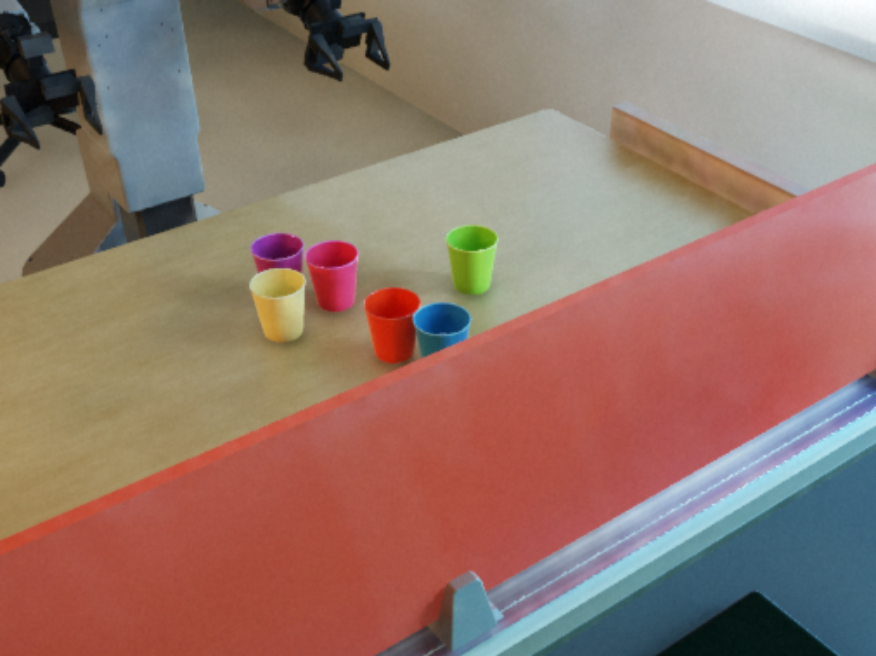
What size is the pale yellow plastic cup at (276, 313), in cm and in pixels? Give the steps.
Physical span ≈ 10.3 cm
Edges: (276, 268), (276, 342)
Span in the image = 342 − 268 = 74 px
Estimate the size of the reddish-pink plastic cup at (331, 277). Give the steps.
Physical span ≈ 10.2 cm
Edges: (331, 241), (331, 311)
Span in the image = 311 − 241 = 70 px
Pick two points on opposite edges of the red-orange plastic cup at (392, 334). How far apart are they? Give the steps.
Physical span ≈ 10.3 cm
Edges: (392, 287), (392, 363)
Span in the image = 363 − 287 = 76 px
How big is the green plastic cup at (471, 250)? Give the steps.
Physical span ≈ 10.3 cm
Edges: (471, 225), (471, 293)
Span in the image = 293 − 225 = 68 px
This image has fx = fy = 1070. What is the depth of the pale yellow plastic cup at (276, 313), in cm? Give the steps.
Distance from the camera = focal length × physical span ÷ span in the image = 1070 × 10.3 ÷ 74 = 148.9 cm
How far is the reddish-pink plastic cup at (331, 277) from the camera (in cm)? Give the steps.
Distance from the camera = focal length × physical span ÷ span in the image = 1070 × 10.2 ÷ 70 = 155.9 cm
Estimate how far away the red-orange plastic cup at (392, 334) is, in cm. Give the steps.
Distance from the camera = focal length × physical span ÷ span in the image = 1070 × 10.3 ÷ 76 = 145.0 cm
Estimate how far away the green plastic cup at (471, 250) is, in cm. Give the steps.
Distance from the camera = focal length × physical span ÷ span in the image = 1070 × 10.3 ÷ 68 = 162.1 cm
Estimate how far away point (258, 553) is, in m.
0.806
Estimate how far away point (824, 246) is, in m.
1.076
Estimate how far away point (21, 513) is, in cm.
122.9
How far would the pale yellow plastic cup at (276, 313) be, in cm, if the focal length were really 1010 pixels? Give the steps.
Distance from the camera = focal length × physical span ÷ span in the image = 1010 × 10.3 ÷ 74 = 140.6 cm
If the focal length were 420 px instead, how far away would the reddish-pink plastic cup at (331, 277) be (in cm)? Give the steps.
Distance from the camera = focal length × physical span ÷ span in the image = 420 × 10.2 ÷ 70 = 61.2 cm
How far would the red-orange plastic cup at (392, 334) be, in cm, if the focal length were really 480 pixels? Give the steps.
Distance from the camera = focal length × physical span ÷ span in the image = 480 × 10.3 ÷ 76 = 65.1 cm
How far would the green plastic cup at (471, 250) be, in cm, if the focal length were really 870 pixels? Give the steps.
Distance from the camera = focal length × physical span ÷ span in the image = 870 × 10.3 ÷ 68 = 131.8 cm
